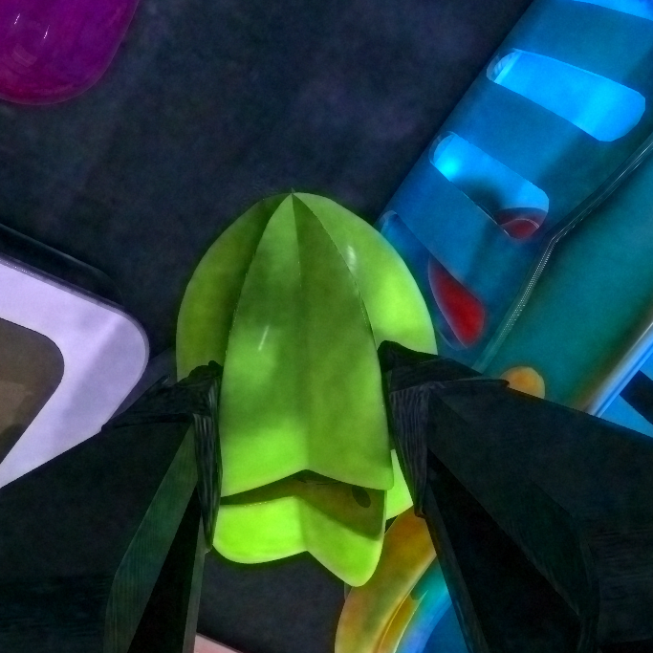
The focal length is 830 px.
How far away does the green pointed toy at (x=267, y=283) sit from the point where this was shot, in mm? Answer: 130 millimetres
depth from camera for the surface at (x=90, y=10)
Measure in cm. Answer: 17.6 centimetres
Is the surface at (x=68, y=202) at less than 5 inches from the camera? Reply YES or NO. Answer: NO
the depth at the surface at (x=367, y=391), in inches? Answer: 5.3 inches
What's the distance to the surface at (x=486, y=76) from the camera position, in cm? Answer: 26.0 centimetres
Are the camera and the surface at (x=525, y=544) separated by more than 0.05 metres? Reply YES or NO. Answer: YES
